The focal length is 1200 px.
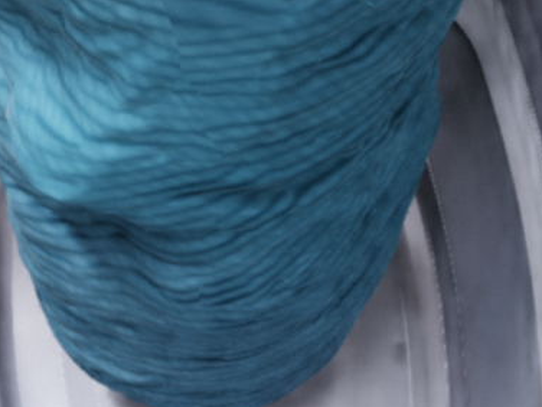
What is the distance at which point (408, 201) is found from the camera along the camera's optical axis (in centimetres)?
30.6

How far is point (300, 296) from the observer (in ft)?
0.92

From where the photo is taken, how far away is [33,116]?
9.42 inches

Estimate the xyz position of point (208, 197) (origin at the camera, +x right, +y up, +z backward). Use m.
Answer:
(-0.013, 0.001, -0.242)

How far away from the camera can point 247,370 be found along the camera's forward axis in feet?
1.02

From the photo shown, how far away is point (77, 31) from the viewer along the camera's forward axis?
214 millimetres

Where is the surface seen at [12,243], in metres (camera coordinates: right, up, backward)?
(-0.087, -0.013, -0.399)

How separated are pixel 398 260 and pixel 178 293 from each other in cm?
15.1

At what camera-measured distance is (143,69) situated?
0.694ft

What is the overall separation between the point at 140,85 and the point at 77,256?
7.7 cm

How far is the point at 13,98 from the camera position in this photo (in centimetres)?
24.7

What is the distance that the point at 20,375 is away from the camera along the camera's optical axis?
1.268 feet

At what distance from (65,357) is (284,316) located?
0.412 ft

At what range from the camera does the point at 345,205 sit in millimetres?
262

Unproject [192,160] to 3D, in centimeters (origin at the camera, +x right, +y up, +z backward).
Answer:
(-1.5, 0.8, -23.1)

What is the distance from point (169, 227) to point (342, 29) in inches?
2.35
